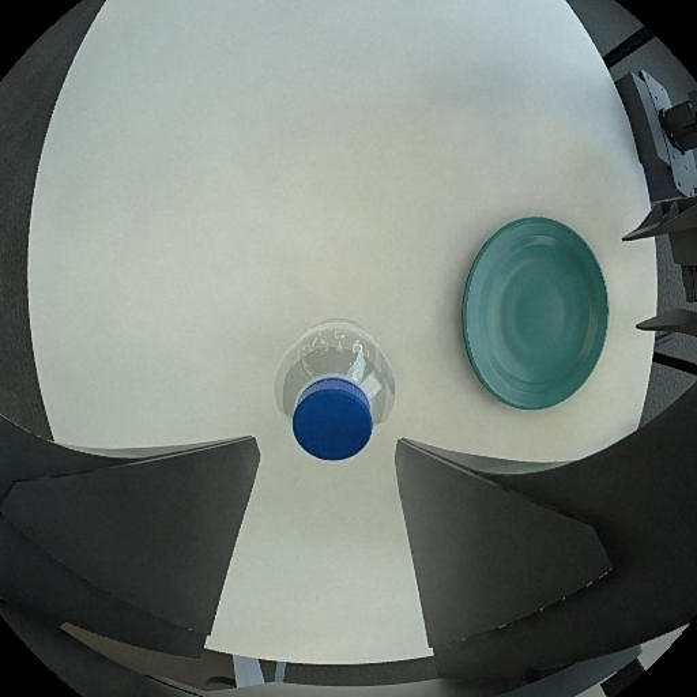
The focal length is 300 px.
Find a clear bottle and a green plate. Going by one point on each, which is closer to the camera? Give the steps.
Clear bottle: pixel (347, 358), depth ≈ 12.9 cm
Green plate: pixel (537, 364), depth ≈ 23.8 cm
Depths: 12.9 < 23.8
Closer: clear bottle
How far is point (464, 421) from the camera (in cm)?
25.1
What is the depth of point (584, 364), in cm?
23.1
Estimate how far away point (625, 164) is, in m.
0.202
